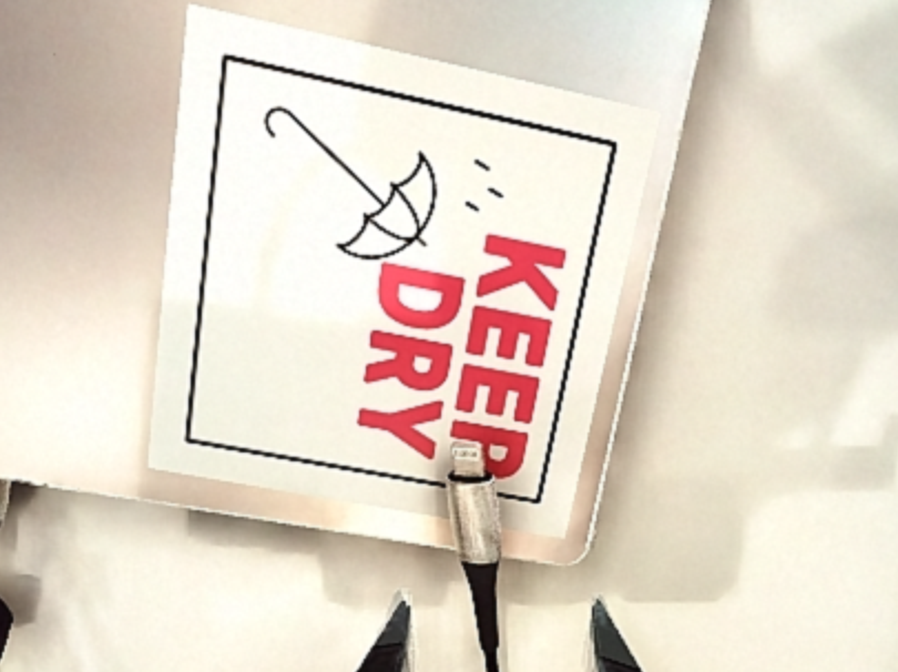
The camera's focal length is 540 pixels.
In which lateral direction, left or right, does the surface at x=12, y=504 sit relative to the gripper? Left.
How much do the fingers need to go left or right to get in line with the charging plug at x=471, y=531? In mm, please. Left: 6 millimetres.
